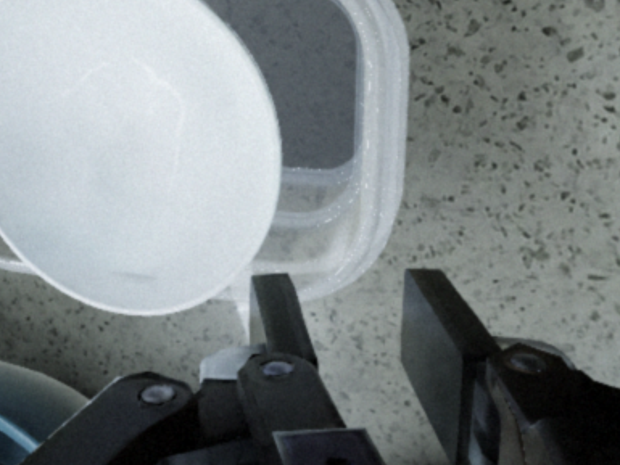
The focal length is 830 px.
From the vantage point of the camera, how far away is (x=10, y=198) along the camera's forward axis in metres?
0.319

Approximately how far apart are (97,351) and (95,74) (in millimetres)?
196

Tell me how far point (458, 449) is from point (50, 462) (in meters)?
0.070

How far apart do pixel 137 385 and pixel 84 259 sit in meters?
0.214

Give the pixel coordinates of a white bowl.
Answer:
(179,156)

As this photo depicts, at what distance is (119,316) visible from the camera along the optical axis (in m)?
0.461

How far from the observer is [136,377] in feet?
0.400

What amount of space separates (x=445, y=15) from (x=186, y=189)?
0.137 m

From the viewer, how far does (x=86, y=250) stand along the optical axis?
1.071ft

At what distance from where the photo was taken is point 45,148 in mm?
332

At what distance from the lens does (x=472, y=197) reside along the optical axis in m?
0.393

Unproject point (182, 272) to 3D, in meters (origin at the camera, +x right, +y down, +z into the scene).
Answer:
(-0.049, 0.015, 0.315)

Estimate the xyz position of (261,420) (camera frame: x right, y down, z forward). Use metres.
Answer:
(-0.007, 0.025, 0.112)

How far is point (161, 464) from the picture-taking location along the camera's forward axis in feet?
0.376

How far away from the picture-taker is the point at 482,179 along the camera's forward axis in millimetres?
390
